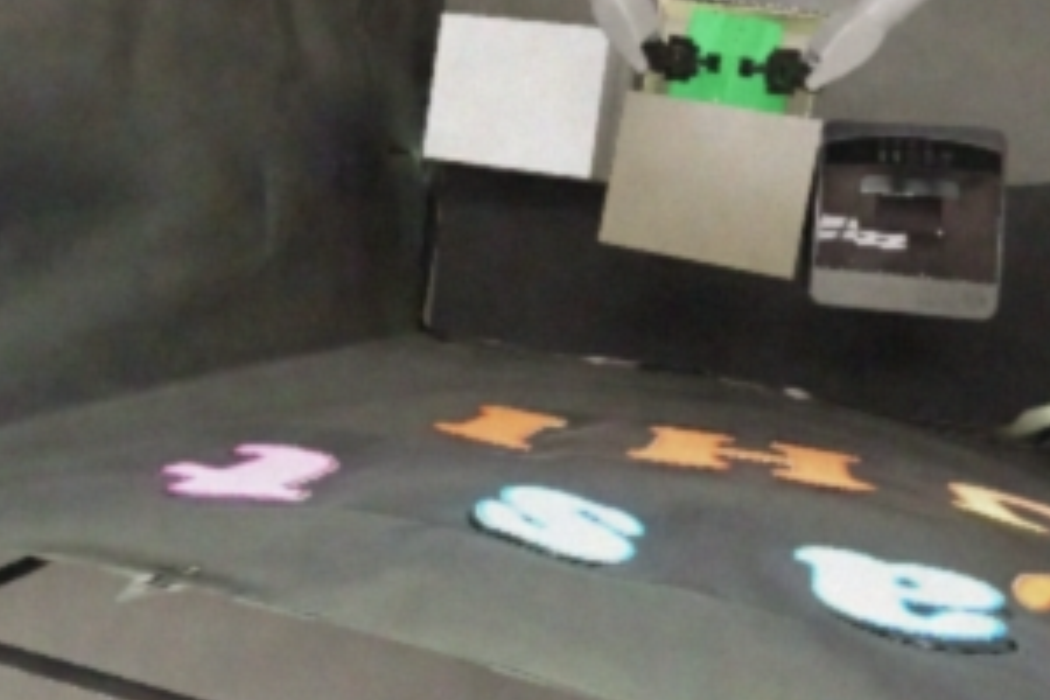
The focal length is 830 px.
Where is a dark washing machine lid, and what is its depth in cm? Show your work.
Location: (911, 204)
Opposite edges: (819, 214), (996, 228)
Span in the image = √((996 − 819)² + (228 − 214)²) = 178 px
Physical span ≈ 41.1 cm
Depth = focal length × physical span ÷ span in the image = 830 × 41.1 ÷ 178 = 191.6 cm
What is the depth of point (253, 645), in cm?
214.0
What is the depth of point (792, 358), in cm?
272.2
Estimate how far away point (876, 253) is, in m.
2.006
